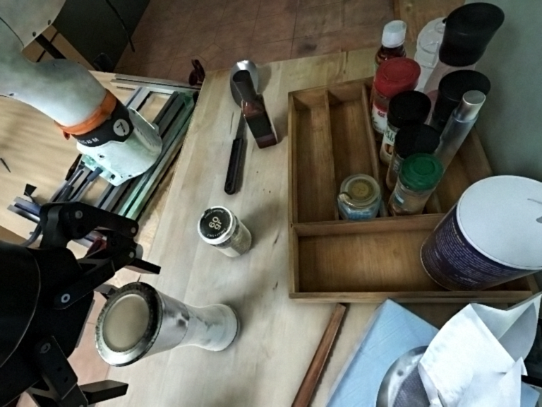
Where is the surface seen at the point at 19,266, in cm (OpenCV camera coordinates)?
(-12.0, 3.0, 12.6)

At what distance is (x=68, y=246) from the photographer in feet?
2.113

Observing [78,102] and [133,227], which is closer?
[133,227]

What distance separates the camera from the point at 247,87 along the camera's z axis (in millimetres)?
395

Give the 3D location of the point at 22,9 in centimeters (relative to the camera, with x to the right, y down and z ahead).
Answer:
(-34.9, -27.2, 37.2)

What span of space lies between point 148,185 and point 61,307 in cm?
50.7

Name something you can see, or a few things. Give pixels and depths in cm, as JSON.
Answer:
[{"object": "slim cylindrical container", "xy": [452, 142], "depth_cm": 31.4}, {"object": "spice bottle", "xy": [404, 205], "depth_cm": 33.4}, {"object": "brown bottle", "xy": [253, 101], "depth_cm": 42.0}, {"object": "salt grinder", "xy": [171, 323], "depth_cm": 23.6}]

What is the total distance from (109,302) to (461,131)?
398mm

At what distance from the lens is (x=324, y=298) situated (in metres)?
0.324

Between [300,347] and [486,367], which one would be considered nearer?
[486,367]

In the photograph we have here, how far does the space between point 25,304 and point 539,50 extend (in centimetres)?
48.6

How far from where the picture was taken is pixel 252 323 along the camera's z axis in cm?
38.1

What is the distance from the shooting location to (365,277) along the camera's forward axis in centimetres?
36.1

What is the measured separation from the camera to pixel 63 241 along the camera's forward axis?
0.555 feet

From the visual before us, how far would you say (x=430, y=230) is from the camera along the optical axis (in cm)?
36.6

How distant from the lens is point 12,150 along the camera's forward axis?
873 millimetres

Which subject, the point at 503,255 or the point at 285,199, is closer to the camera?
the point at 503,255

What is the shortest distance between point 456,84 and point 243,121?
369 mm
